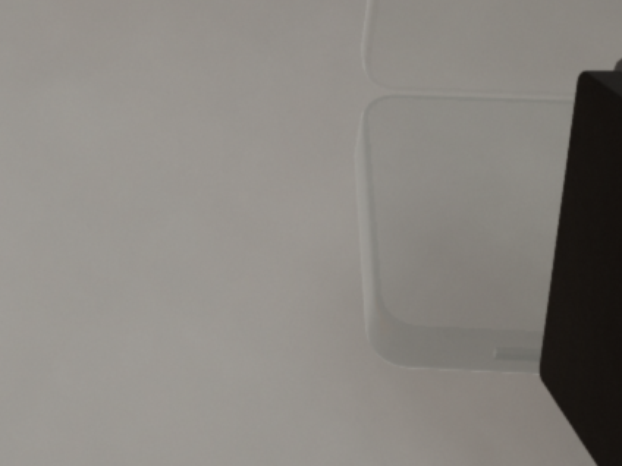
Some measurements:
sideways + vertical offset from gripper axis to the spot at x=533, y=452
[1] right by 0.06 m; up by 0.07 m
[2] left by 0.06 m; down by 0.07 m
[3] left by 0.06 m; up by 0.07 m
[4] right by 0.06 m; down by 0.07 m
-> [4]
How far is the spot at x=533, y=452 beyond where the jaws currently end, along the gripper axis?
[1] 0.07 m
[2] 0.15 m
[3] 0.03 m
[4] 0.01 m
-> [1]
